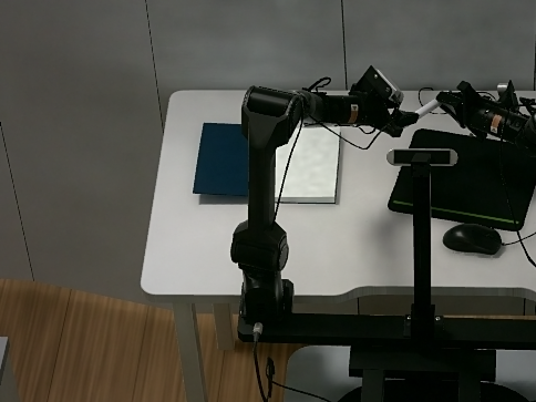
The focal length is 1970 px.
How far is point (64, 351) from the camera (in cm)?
472.5
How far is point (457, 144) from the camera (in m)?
4.10
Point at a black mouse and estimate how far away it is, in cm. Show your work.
Pixel: (466, 234)
Endpoints: (444, 235), (501, 241)
Size in the image = √((501 − 444)² + (241 − 235)²) = 57 px
Actual size ≈ 11.3 cm
Distance = focal length × actual size ÷ size in the image = 1970 × 11.3 ÷ 57 = 390.5 cm
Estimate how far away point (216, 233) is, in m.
3.94
